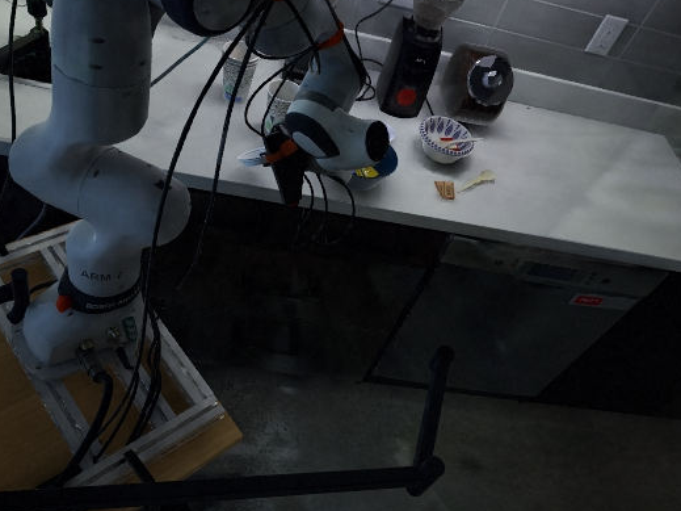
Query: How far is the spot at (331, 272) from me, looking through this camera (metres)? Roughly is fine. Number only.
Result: 1.5
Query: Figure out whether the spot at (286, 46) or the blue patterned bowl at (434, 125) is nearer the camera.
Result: spot at (286, 46)
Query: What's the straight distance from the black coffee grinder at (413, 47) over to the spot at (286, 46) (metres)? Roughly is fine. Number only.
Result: 0.8
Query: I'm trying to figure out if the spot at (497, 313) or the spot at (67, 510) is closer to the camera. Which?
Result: spot at (67, 510)
